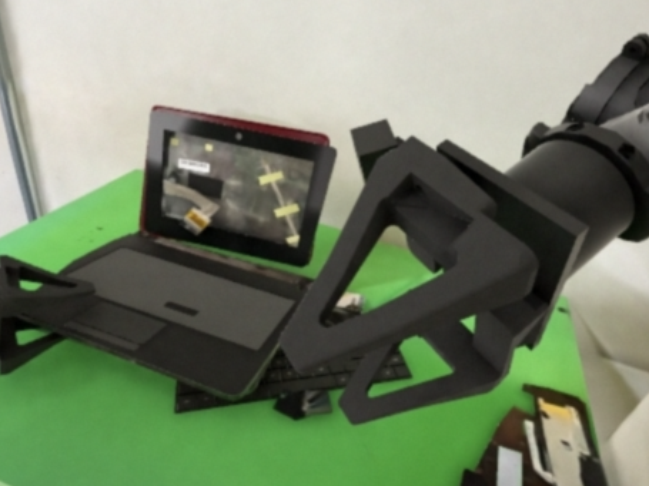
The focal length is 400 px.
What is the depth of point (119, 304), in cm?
42.2
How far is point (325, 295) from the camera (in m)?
0.136
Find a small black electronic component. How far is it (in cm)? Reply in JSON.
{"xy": [285, 405], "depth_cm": 40.2}
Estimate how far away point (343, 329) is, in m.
0.128
